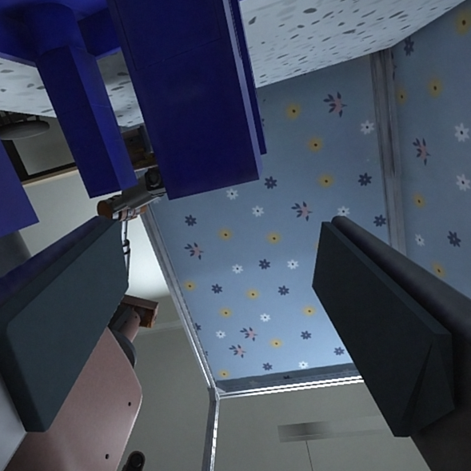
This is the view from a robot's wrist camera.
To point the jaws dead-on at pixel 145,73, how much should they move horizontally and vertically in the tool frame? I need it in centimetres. Left by 2.1 cm, up by 4.7 cm.
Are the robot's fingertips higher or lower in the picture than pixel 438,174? Lower.
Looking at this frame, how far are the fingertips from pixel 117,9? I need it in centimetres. 7.1 cm.
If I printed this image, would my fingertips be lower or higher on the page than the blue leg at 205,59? Lower.
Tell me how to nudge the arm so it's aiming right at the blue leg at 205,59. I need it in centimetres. Left by 0.4 cm, up by 4.9 cm.
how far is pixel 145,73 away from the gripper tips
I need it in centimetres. 5.5 cm.
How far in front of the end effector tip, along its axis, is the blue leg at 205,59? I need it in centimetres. 1.7 cm.
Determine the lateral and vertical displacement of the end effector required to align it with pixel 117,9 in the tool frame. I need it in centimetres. Left by 2.8 cm, up by 6.2 cm.
